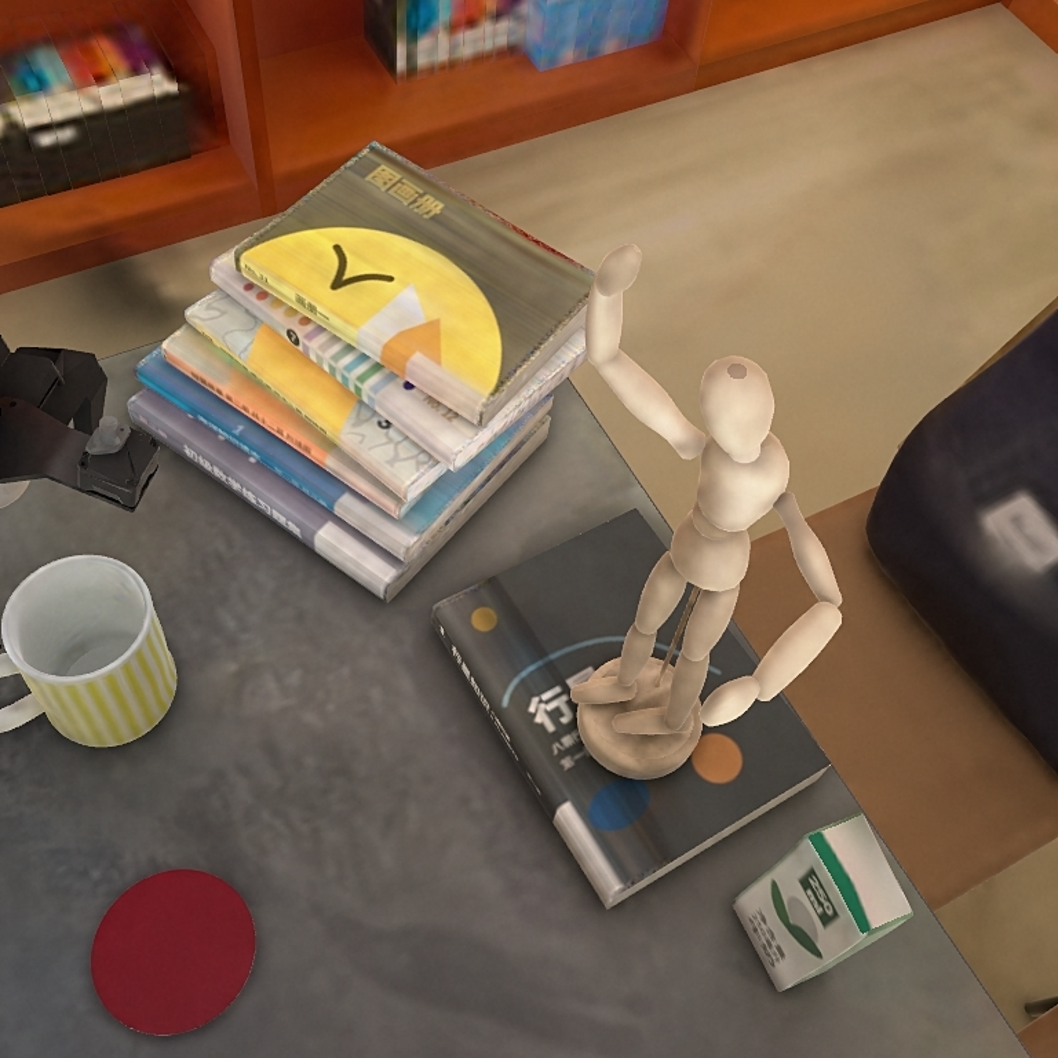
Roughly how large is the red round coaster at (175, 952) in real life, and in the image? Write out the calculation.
Real span ≈ 8.7 cm
Opposite edges: (118, 897), (227, 1006)
Span in pixels = √((227 − 118)² + (1006 − 897)²) = 154 px
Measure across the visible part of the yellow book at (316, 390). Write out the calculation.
Real span ≈ 3.4 cm
Opposite edges: (298, 413), (329, 374)
Span in pixels = √((329 − 298)² + (413 − 374)²) = 50 px
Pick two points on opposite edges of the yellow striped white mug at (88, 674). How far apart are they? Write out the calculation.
Real span ≈ 11.5 cm
Opposite edges: (88, 555), (88, 745)
Span in pixels = 745 − 555 = 190 px
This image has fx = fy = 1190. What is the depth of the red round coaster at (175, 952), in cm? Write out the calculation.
Distance from the camera = focal length × real span / span in pixels = 1190 × 8.7 / 154 = 67.2 cm
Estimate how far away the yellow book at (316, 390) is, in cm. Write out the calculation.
Distance from the camera = focal length × real span / span in pixels = 1190 × 3.4 / 50 = 80.9 cm
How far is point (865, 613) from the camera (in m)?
1.205
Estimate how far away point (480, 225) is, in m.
0.824
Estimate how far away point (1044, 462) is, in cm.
103.0
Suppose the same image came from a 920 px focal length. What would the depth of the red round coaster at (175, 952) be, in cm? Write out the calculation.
Distance from the camera = focal length × real span / span in pixels = 920 × 8.7 / 154 = 52.0 cm
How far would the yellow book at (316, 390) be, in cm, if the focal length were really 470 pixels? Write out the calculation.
Distance from the camera = focal length × real span / span in pixels = 470 × 3.4 / 50 = 32.0 cm
